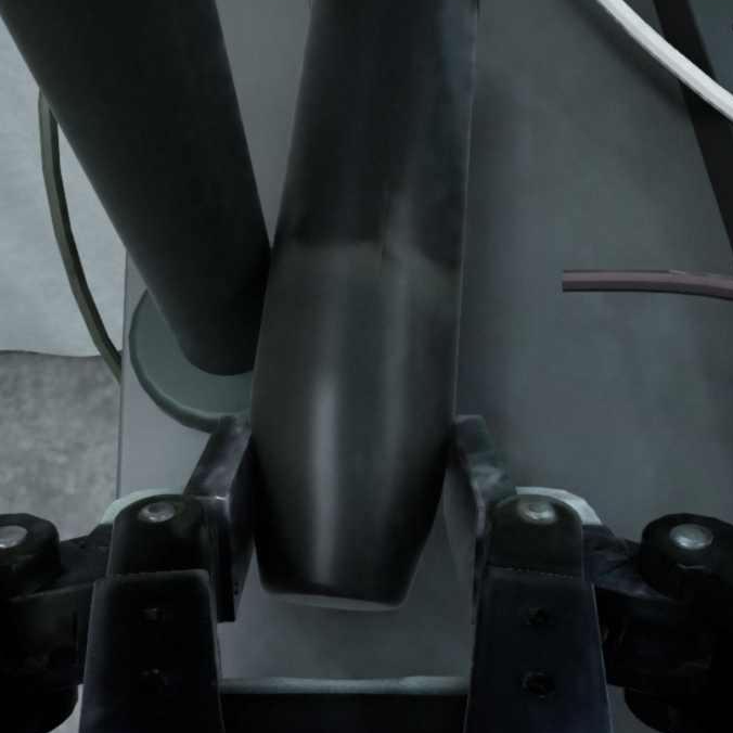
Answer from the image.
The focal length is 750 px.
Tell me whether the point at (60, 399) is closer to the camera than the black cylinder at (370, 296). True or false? False.
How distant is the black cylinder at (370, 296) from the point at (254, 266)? ~2.8 cm.
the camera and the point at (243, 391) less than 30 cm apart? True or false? True.
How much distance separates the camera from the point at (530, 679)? ~6.6 cm.
